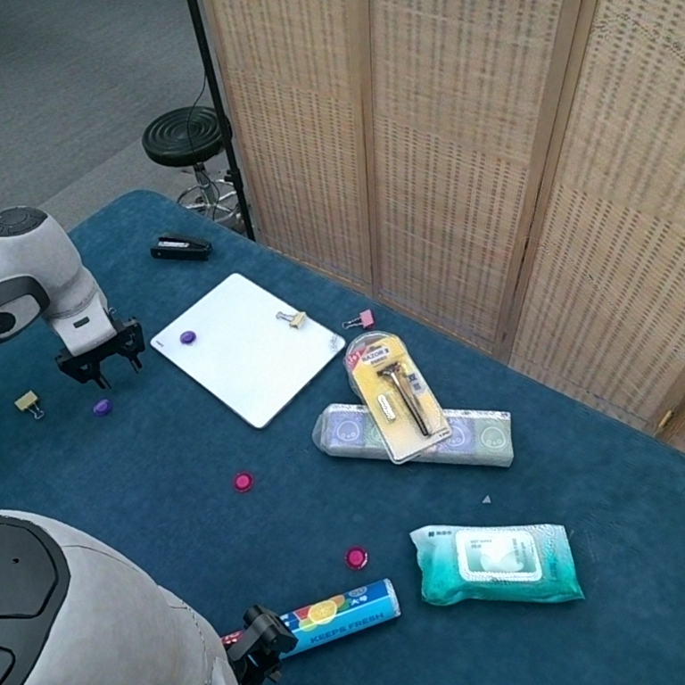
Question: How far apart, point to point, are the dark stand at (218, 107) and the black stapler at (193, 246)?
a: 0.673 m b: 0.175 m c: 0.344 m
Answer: a: 0.673 m

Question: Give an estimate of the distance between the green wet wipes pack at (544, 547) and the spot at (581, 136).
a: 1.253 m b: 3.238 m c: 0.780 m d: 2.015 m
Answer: c: 0.780 m

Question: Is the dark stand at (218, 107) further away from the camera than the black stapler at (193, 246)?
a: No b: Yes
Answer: b: Yes

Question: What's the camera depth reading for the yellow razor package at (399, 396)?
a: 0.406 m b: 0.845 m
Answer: b: 0.845 m

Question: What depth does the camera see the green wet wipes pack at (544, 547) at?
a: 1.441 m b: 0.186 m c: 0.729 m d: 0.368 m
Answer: c: 0.729 m

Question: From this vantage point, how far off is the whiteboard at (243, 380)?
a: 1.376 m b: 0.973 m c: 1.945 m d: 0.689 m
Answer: b: 0.973 m

